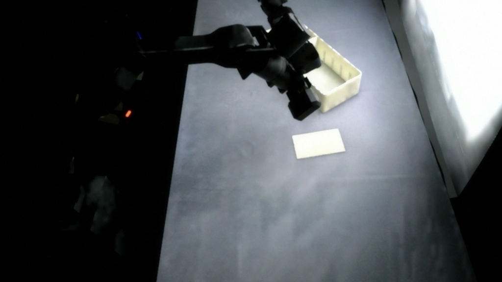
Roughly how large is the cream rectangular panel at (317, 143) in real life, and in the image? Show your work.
Physical span ≈ 11.2 cm
Opposite edges: (294, 147), (341, 140)
Span in the image = √((341 - 294)² + (147 - 140)²) = 48 px
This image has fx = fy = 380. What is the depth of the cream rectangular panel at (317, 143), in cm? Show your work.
Distance = focal length × physical span / span in the image = 380 × 11.2 / 48 = 88.7 cm
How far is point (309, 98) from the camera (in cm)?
76.2
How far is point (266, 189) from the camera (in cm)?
85.3
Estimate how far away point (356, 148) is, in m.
0.889
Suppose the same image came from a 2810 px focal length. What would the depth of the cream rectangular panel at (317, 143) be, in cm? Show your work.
Distance = focal length × physical span / span in the image = 2810 × 11.2 / 48 = 655.7 cm
